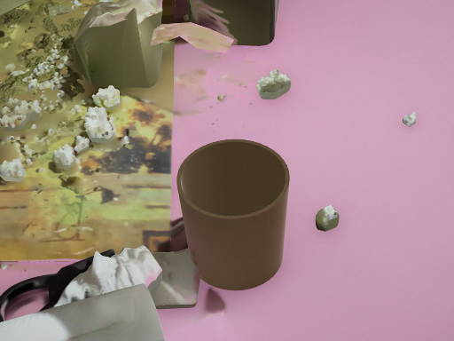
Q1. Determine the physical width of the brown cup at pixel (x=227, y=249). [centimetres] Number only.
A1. 8

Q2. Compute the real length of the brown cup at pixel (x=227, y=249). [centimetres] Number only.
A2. 11

